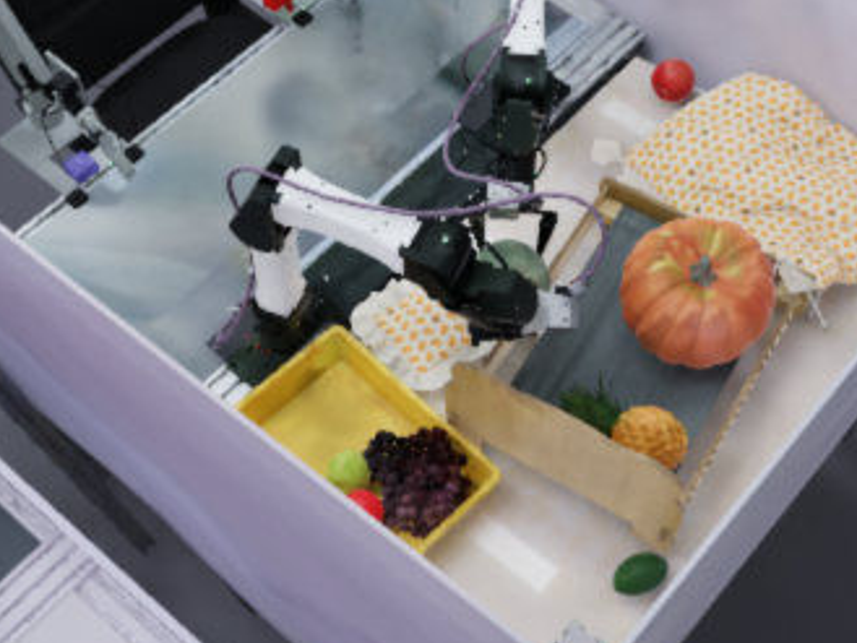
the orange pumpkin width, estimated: 0.23 m
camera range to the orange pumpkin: 1.57 m
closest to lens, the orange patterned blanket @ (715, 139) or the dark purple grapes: The dark purple grapes
